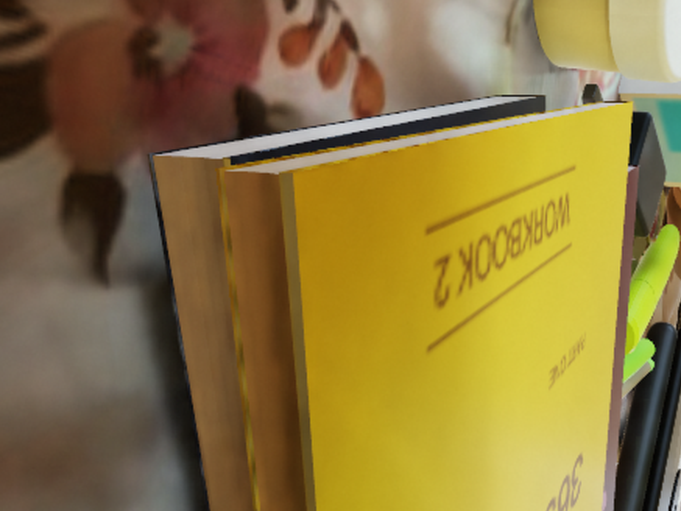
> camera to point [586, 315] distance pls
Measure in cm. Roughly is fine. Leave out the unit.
14
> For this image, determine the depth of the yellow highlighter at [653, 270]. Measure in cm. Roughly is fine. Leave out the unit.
31
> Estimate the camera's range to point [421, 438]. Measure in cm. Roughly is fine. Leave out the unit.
8
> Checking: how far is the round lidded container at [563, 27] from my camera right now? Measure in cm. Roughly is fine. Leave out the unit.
19
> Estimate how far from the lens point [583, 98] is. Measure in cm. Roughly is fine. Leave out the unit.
22
